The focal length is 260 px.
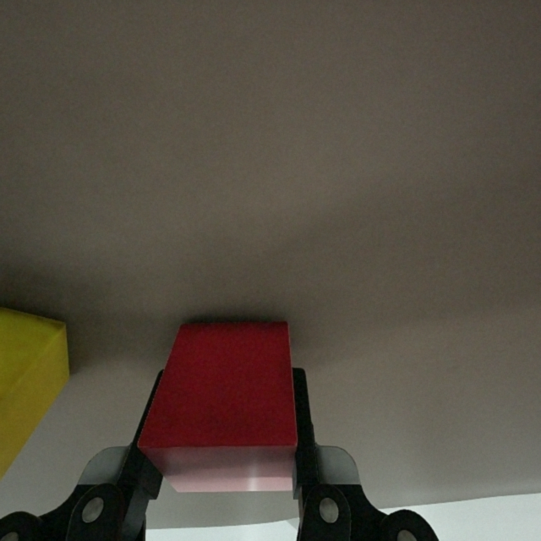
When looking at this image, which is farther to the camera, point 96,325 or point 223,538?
point 223,538

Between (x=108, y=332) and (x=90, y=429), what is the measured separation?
0.385 ft

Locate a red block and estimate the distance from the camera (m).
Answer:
(224, 425), 0.080 m

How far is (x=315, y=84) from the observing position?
0.06 m

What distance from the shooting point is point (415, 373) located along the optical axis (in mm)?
139

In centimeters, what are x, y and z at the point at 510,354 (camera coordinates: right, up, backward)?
(12.1, -4.2, -12.9)

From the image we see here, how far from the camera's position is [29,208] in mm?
81

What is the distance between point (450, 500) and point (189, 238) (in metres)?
0.46

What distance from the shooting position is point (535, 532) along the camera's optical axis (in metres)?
0.48

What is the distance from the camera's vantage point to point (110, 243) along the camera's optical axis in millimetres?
90

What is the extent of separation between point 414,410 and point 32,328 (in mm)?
210

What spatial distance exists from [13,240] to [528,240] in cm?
17.8

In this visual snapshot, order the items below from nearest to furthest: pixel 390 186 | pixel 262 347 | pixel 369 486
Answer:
pixel 390 186 < pixel 262 347 < pixel 369 486

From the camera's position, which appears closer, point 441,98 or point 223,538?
point 441,98

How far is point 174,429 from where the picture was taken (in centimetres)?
7.9

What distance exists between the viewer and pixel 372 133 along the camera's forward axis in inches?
2.73

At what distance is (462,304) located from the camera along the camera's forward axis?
0.11 metres

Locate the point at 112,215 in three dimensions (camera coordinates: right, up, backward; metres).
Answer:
(-0.051, 0.018, -0.083)
